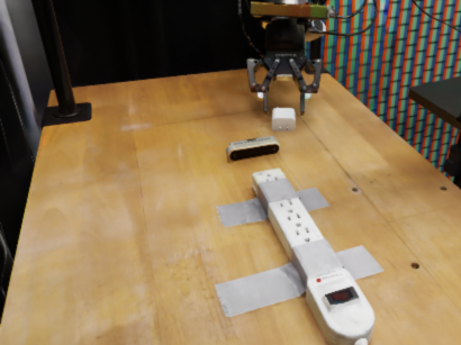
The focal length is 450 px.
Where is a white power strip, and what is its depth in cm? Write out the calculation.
Location: (333, 325)
Endpoints: (323, 273), (359, 344)
Size in pixels = √((359 - 323)² + (344 - 273)²) = 80 px
Actual size ≈ 8.4 cm
Distance = focal length · actual size / size in pixels = 450 · 8.4 / 80 = 47.2 cm
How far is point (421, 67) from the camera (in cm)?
145.6
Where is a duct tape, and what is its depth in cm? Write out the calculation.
Location: (317, 260)
Endpoints: (218, 294), (366, 250)
Size in pixels = √((366 - 218)² + (294 - 250)²) = 154 px
Actual size ≈ 18.5 cm
Distance = focal length · actual size / size in pixels = 450 · 18.5 / 154 = 54.1 cm
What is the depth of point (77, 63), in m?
0.956
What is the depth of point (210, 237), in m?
0.576
